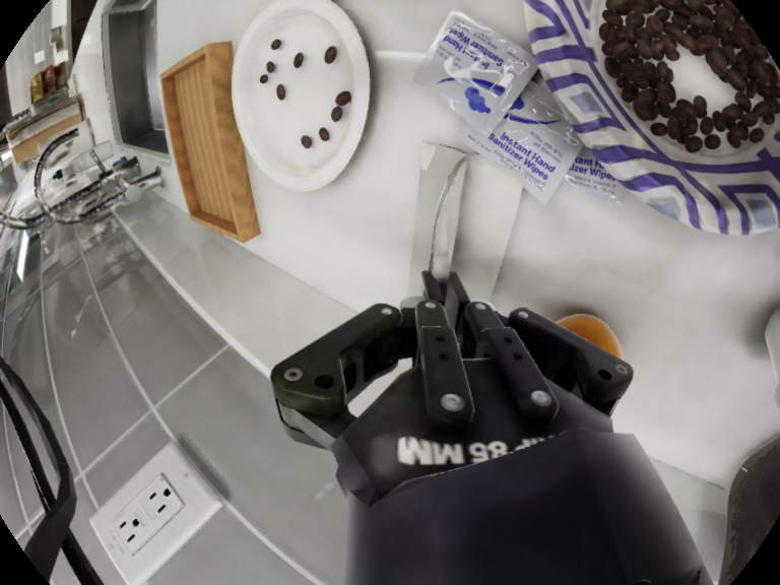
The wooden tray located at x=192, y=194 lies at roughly 13.8 in from the camera.
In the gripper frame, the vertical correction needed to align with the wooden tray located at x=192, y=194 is 1.5 in up.
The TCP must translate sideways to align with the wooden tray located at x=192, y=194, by 11.6 in to the left.
